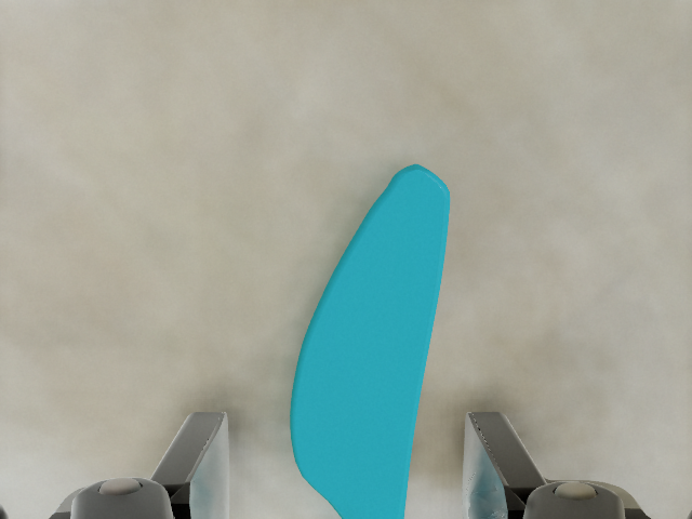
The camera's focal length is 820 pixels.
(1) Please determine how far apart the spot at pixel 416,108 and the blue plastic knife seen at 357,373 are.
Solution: I'd say 47 mm.
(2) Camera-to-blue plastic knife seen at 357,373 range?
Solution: It's 143 mm away.
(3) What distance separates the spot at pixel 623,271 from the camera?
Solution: About 138 mm from the camera.
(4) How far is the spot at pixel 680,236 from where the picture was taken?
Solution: 135 mm.
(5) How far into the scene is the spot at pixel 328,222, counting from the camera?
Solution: Looks like 134 mm.
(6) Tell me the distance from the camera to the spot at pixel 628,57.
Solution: Estimated at 121 mm.
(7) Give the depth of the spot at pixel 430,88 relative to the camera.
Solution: It's about 123 mm away.
